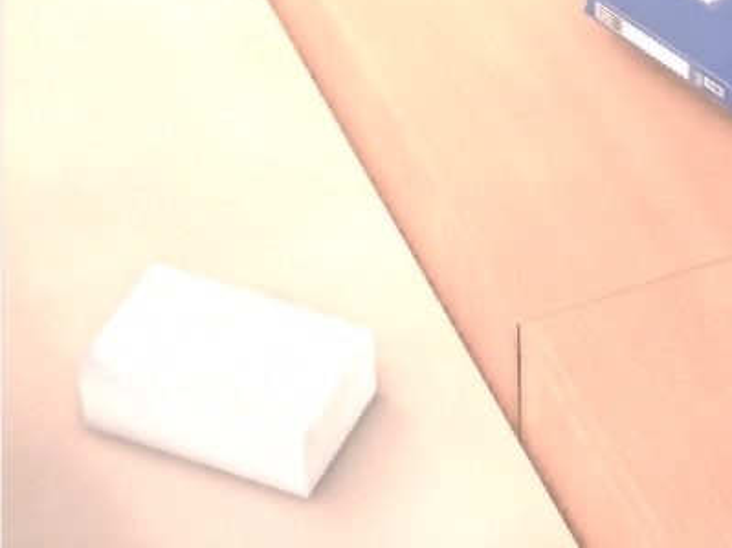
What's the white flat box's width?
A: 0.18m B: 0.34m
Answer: A
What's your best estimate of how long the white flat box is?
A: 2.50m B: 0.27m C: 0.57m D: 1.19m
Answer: B
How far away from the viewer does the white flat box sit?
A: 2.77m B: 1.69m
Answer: A
